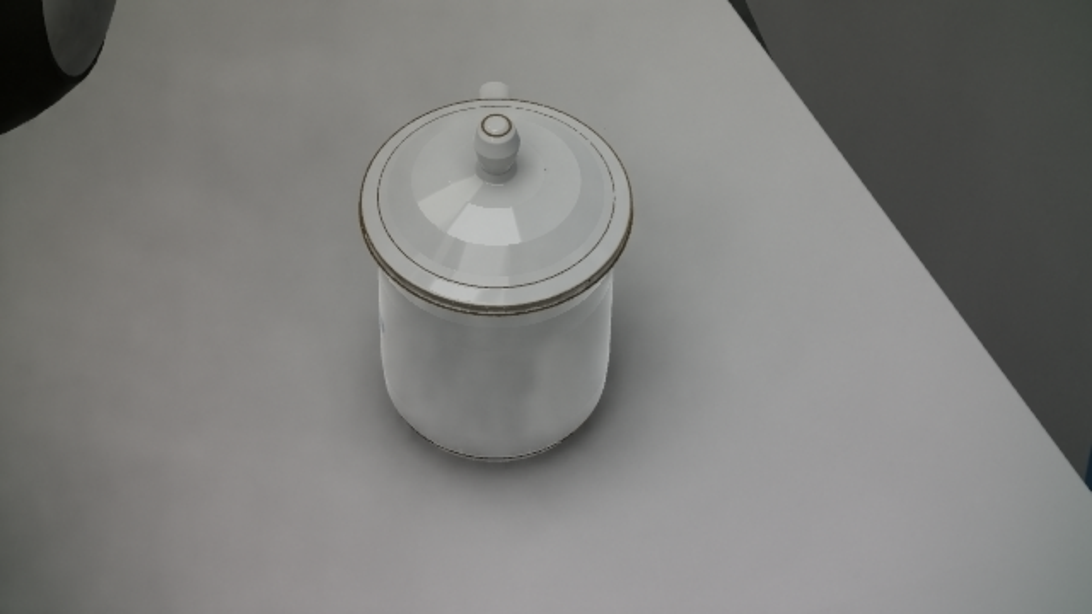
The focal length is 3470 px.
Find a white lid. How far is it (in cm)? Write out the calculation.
Pixel: (478, 220)
Edge pixels: (360, 203), (633, 203)
Apparent size = 633 - 360 = 273 px
True size ≈ 9.0 cm
Distance = focal length * true size / apparent size = 3470 * 9.0 / 273 = 114.4 cm
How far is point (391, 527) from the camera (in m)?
1.19
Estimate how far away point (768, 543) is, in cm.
119.2
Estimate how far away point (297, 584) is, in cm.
117.9
